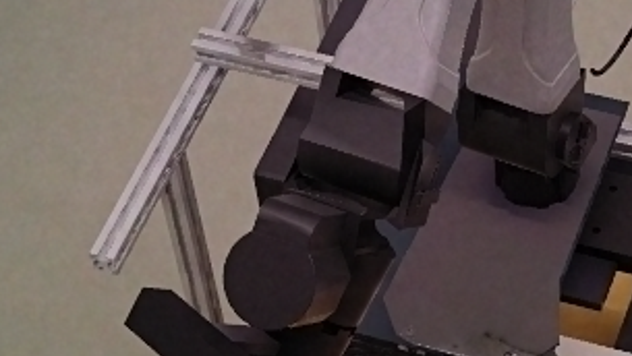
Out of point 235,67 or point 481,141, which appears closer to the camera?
point 481,141

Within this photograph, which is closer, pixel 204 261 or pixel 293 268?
pixel 293 268

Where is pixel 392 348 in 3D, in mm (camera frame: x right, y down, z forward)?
(63, 141, 1965)

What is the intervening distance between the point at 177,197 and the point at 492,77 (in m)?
0.36

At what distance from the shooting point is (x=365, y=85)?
1407 millimetres

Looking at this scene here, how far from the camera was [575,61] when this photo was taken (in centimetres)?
158.4

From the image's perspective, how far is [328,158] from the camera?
4.491 feet

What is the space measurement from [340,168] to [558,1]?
9.73 inches

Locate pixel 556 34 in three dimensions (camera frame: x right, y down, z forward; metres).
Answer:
(0.158, -0.095, 1.552)

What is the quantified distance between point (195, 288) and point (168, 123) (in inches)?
7.34

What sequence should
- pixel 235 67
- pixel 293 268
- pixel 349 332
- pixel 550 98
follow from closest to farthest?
pixel 293 268 → pixel 349 332 → pixel 550 98 → pixel 235 67

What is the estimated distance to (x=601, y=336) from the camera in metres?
2.08

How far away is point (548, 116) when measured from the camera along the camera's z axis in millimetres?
1568

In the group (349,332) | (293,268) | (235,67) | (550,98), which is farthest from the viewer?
(235,67)

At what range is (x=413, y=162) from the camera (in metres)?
1.37

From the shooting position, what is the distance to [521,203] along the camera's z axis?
1676mm

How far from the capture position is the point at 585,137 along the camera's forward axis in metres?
1.62

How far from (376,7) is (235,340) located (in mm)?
208

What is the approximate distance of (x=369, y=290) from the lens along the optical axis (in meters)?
1.38

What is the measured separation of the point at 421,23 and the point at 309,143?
0.312 feet

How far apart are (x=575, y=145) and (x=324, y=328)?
0.30 meters

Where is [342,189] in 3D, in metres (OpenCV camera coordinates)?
(0.016, 0.007, 1.409)
